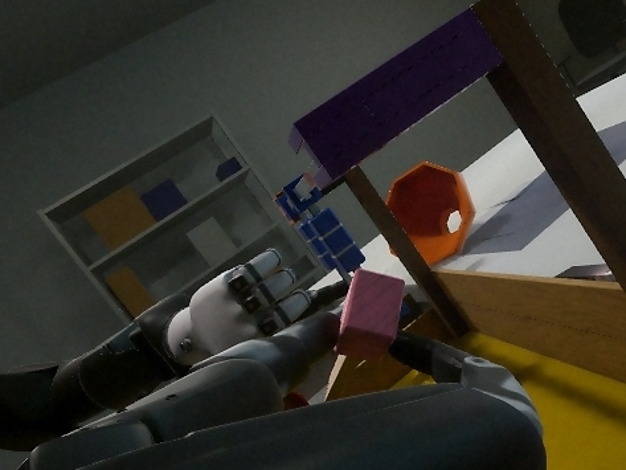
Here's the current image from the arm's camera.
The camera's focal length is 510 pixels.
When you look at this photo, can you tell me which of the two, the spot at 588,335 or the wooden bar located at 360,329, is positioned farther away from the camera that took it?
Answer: spot at 588,335
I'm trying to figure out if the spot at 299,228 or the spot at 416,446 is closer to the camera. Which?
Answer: spot at 416,446
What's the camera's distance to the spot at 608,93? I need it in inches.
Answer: 33.5
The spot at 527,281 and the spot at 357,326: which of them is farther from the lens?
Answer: spot at 527,281
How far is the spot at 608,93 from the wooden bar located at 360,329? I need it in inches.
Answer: 35.4
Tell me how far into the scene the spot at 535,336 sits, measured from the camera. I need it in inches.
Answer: 13.6
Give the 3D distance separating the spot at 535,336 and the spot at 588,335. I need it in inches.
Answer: 2.8
